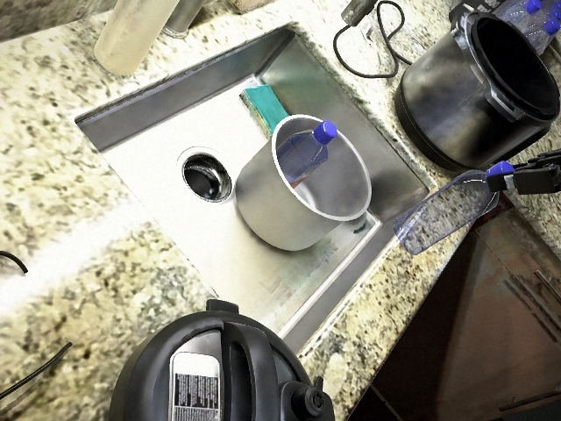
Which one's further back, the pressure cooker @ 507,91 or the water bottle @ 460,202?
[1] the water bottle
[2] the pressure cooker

2

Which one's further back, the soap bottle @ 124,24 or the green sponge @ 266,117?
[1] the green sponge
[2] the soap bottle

1

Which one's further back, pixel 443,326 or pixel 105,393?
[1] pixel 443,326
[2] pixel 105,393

1

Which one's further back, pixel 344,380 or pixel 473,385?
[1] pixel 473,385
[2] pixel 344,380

1

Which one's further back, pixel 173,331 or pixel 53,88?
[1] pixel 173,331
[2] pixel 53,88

2

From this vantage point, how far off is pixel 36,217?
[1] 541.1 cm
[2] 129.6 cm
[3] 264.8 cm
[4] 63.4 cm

4

